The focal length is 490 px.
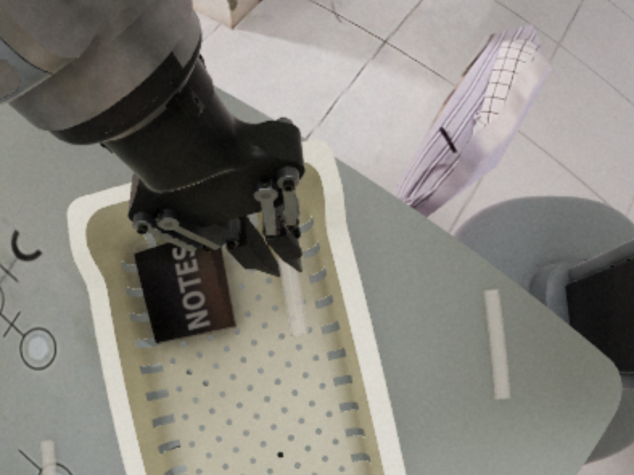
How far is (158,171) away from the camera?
190mm

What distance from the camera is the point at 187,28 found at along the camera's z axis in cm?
15.3

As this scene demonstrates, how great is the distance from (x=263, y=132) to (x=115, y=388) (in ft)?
0.662

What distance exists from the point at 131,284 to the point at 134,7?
279 mm

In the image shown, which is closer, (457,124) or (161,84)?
(161,84)

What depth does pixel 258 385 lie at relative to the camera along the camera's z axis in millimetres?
362

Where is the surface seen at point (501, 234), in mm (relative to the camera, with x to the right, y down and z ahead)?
(345, -13, 886)

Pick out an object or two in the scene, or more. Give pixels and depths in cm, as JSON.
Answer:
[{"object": "lavender striped cloth", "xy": [469, 144], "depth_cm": 98.0}, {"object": "black notebook", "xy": [185, 284], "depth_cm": 36.5}, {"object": "white plastic slotted basket", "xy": [100, 214], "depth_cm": 31.6}]

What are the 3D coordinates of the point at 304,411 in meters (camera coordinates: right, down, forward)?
(-0.009, 0.132, 0.359)

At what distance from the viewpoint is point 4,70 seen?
0.097 meters

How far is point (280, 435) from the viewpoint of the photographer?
1.158 ft

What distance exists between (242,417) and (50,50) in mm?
314

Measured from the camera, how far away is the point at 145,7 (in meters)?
0.128

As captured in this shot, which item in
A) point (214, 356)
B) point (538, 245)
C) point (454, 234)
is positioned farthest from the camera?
point (454, 234)

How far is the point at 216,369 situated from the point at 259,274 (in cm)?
8.2

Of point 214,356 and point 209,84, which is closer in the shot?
point 209,84

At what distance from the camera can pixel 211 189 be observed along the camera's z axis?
22.6 cm

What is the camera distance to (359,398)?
33.1cm
